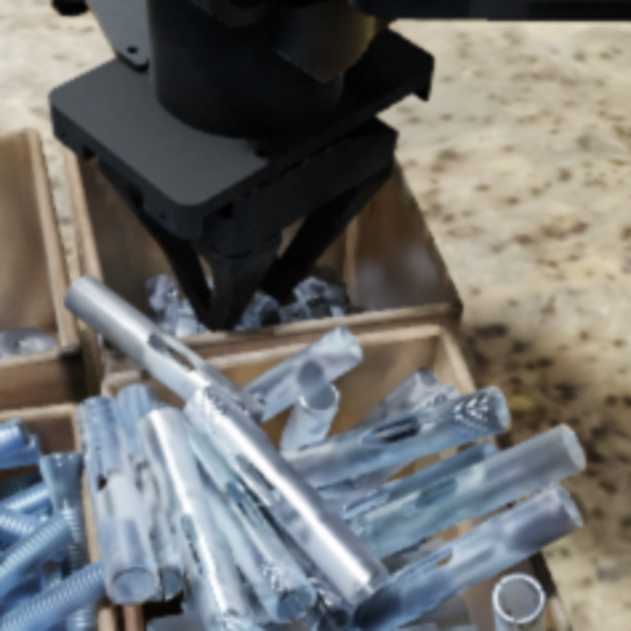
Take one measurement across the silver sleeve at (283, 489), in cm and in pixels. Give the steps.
True span ≈ 7.0 cm
Edge pixels: (198, 391), (374, 593)
Span in the image = √((374 - 198)² + (593 - 391)²) = 268 px
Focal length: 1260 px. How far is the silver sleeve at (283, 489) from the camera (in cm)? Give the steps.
Depth = focal length · true span / span in the image = 1260 · 7.0 / 268 = 32.9 cm
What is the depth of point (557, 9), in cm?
26.2
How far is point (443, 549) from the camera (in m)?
0.321
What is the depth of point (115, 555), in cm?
30.0
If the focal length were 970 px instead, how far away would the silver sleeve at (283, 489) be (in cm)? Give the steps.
Depth = focal length · true span / span in the image = 970 · 7.0 / 268 = 25.3 cm
